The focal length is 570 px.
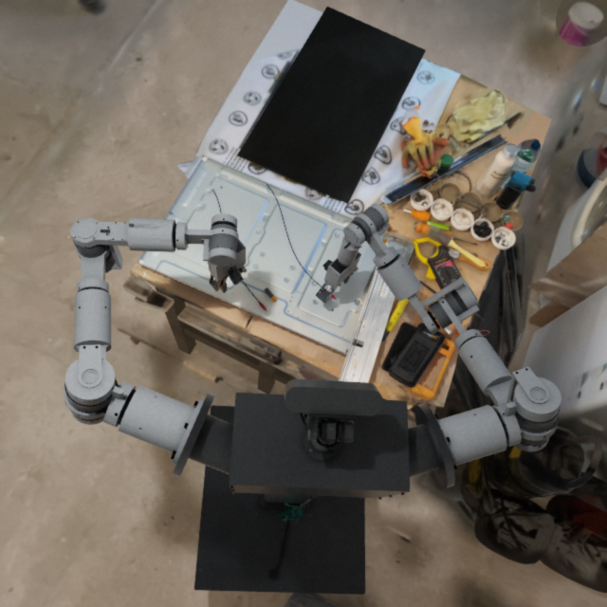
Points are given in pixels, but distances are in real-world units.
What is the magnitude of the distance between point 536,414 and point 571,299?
1.59 m

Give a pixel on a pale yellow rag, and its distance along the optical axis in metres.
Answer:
(475, 115), 2.001 metres

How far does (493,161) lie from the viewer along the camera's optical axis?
178.9 cm

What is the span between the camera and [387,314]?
1.70 meters

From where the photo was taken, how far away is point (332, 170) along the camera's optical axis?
75.54 inches

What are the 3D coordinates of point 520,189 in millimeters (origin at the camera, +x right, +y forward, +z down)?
(679, 1787, -358)

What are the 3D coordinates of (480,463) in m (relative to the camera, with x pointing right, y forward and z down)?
(0.741, 2.389, 0.670)

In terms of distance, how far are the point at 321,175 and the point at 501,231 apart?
618 mm

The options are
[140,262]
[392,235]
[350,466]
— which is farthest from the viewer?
[392,235]

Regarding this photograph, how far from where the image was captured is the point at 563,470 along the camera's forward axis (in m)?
2.02

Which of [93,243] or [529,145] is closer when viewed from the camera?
[93,243]

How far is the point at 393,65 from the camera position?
6.902ft

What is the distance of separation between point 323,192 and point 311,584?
130.5 centimetres

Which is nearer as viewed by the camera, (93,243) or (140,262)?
(93,243)

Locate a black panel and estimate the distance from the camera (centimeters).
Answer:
(343, 50), 211.0 centimeters

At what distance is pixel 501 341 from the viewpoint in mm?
2470

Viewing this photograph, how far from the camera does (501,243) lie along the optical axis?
185.8 cm

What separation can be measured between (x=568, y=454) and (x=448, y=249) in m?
0.88

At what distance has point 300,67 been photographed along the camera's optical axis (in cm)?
206.4
